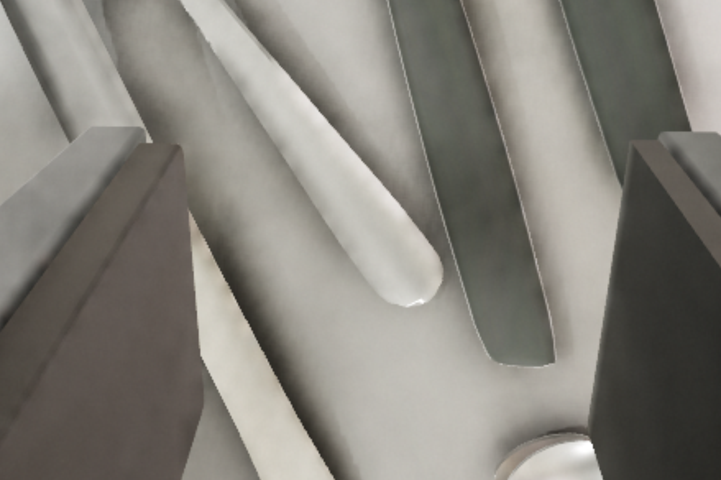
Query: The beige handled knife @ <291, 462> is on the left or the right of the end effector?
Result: That's left.
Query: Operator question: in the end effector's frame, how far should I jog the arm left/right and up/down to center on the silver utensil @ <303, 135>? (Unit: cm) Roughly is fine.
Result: To center the silver utensil @ <303, 135> on the tool axis, the gripper moves 2 cm to the left and 3 cm down.
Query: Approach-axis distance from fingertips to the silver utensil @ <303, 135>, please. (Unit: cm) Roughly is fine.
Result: 13 cm in the pointing direction.
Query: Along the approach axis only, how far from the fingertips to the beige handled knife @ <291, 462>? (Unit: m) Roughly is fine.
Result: Roughly 0.13 m.
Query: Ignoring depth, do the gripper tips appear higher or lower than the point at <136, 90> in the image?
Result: In the image, the gripper tips appear lower than the point at <136, 90>.
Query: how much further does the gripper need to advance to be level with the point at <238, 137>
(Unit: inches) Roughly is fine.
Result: Roughly 6 in ahead of the tips.
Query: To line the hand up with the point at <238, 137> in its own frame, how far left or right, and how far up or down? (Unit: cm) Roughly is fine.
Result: The in-plane displacement from the gripper axis to the point at <238, 137> amounts to 3 cm to the left and 3 cm down.
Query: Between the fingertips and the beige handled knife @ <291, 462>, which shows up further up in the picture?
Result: The fingertips are further up in the picture.
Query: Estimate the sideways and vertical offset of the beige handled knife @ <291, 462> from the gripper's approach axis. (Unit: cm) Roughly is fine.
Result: It's 2 cm to the left and 11 cm down.
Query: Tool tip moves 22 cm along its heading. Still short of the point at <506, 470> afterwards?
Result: No
